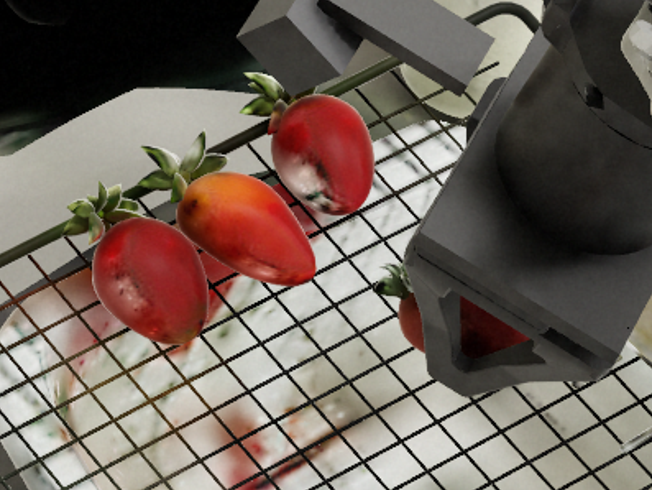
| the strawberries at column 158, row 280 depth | 1.5 meters |
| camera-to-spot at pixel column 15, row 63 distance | 1.6 meters |
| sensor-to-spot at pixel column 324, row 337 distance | 1.5 meters |
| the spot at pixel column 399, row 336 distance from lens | 1.6 meters |
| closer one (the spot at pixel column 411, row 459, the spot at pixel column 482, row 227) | The spot at pixel column 482, row 227 |
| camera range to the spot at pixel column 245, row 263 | 1.5 meters |
